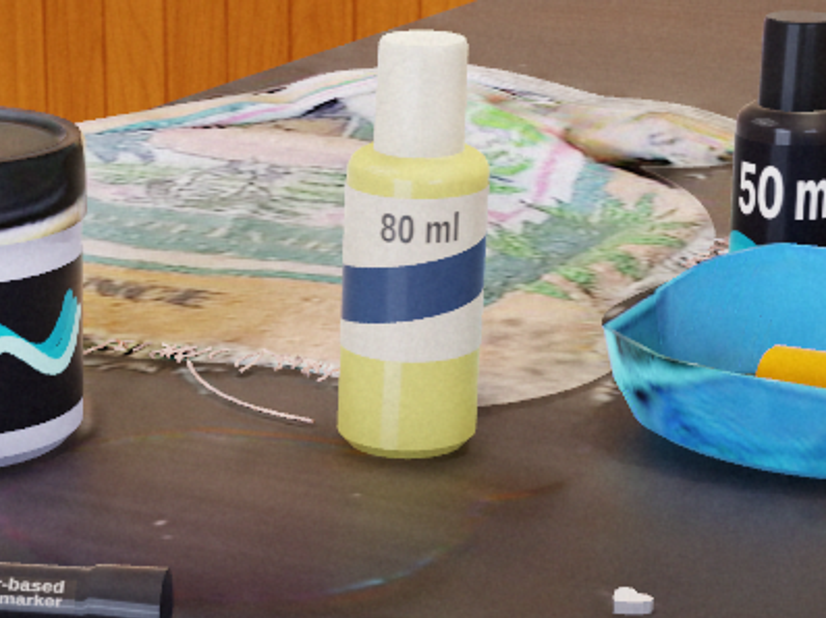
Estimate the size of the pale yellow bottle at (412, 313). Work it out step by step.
True span ≈ 7.3 cm
Edges: (407, 458), (418, 158)
Span in the image = √((418 - 407)² + (458 - 158)²) = 300 px
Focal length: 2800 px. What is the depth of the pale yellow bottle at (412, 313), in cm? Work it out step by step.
Depth = focal length · true span / span in the image = 2800 · 7.3 / 300 = 68.1 cm
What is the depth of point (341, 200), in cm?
91.1
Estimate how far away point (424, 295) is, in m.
0.66
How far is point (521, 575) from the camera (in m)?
0.60
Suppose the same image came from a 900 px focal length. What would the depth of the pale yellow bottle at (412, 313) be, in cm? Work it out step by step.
Depth = focal length · true span / span in the image = 900 · 7.3 / 300 = 21.9 cm
